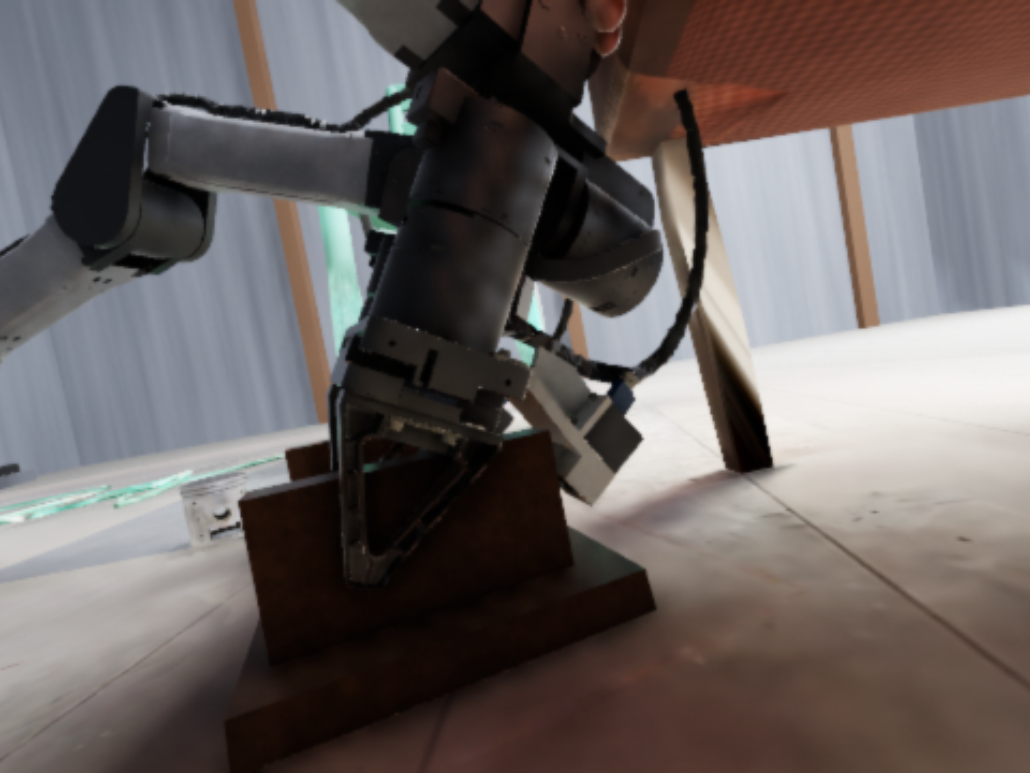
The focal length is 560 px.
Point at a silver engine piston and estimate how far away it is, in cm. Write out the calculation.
Location: (230, 490)
Endpoints: (212, 477), (225, 541)
Size in the image = √((225 - 212)² + (541 - 477)²) = 65 px
Actual size ≈ 5.9 cm
Distance = focal length · actual size / size in the image = 560 · 5.9 / 65 = 50.8 cm
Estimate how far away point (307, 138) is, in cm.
43.3
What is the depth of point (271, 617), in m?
0.212
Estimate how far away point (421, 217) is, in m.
0.230
